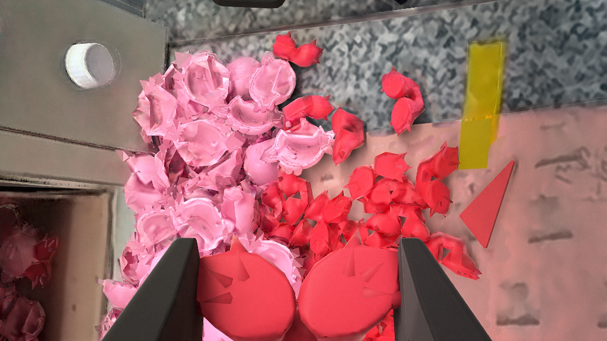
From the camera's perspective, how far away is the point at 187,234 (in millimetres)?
344

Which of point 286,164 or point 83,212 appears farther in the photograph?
point 83,212

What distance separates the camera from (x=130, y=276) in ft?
1.22

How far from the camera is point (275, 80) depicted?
367 mm

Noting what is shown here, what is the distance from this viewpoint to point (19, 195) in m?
0.47

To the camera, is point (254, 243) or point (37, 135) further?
point (37, 135)

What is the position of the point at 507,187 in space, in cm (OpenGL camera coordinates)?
(9.3, -0.8, -30.1)

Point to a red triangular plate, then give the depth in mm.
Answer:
[488, 209], 301 mm

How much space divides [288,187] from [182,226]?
0.06 metres

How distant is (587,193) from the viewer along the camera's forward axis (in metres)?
0.28

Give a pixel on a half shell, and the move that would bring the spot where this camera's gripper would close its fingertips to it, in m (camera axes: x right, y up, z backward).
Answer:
[275,76], offset (-0.015, 0.069, -0.275)

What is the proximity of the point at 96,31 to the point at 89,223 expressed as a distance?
0.13 metres

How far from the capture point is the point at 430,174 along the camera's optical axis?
31.5 cm

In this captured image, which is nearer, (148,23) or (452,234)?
(452,234)

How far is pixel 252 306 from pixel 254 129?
0.27 m

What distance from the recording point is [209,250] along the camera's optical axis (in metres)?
0.34

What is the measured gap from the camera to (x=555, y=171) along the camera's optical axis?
291mm

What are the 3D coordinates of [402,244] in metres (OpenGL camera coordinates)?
(0.015, -0.011, -0.097)

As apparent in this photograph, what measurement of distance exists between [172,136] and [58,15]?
0.297 feet
